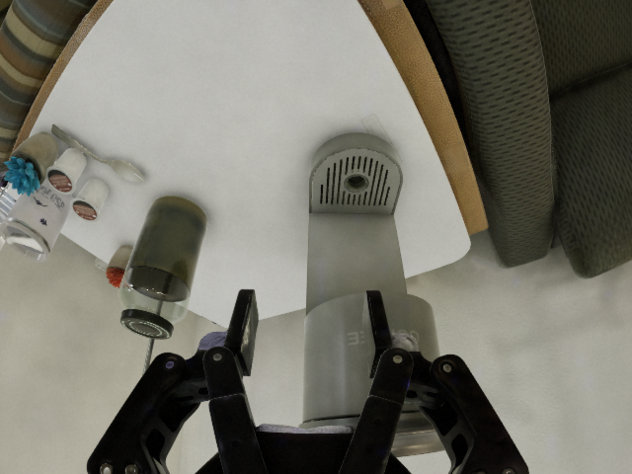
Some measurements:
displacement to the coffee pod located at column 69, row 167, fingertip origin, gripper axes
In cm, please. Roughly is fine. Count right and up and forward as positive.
(-31, 2, 20)

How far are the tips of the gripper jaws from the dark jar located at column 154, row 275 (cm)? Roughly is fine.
25

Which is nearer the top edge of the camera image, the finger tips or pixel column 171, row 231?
pixel column 171, row 231

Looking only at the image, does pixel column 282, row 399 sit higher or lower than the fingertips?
lower

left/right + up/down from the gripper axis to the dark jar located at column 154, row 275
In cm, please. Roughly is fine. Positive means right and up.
(-18, -10)

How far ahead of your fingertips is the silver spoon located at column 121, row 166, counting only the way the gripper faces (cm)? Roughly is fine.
24

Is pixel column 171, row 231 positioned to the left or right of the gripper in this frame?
left

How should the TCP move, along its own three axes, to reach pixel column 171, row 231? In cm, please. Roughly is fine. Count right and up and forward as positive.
(-18, -8, 20)

